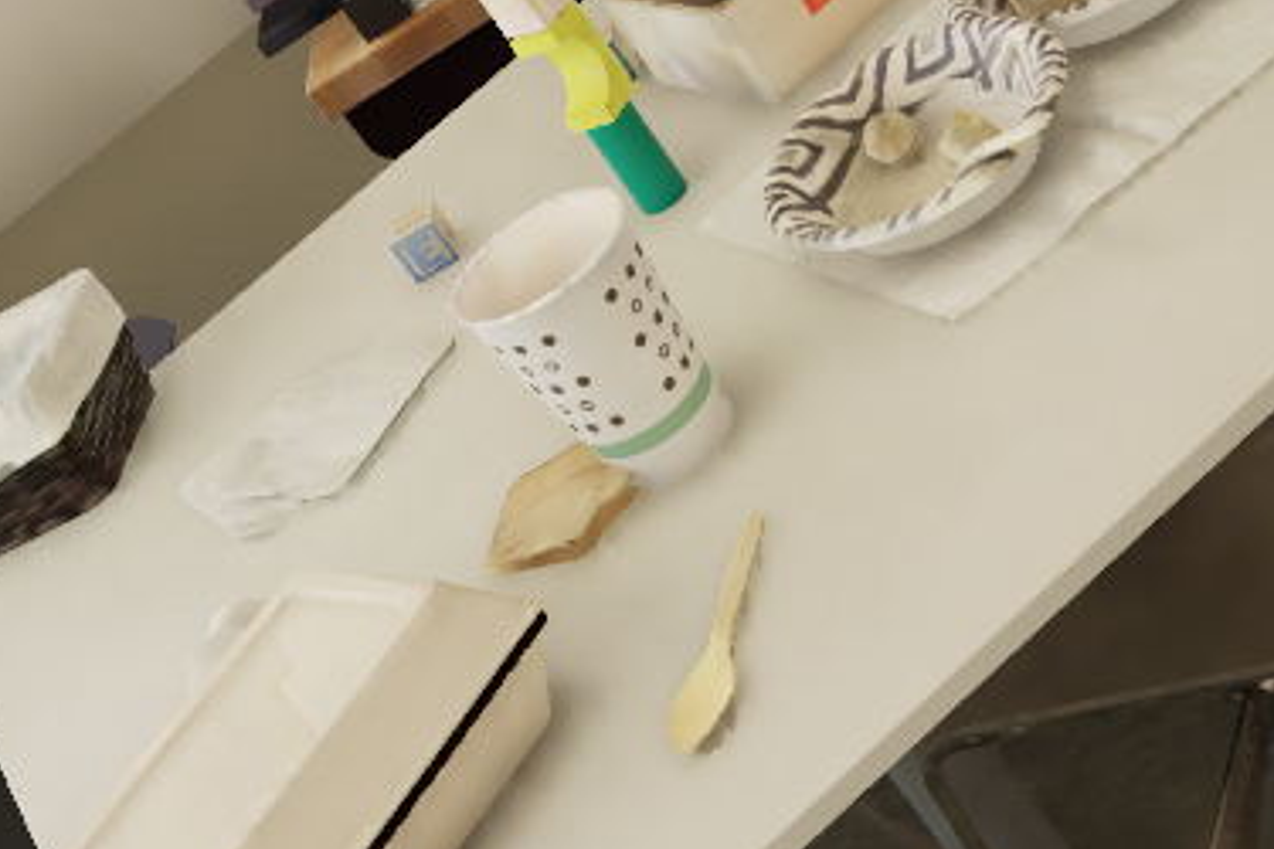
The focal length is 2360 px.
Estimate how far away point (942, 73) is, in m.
1.105
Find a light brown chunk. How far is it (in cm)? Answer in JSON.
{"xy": [572, 504], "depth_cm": 102.7}
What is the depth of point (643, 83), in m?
1.382
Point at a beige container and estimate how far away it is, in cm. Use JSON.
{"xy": [341, 833], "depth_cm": 86.2}
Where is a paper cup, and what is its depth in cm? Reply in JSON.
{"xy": [643, 371], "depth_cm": 99.5}
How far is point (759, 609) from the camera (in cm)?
91.3
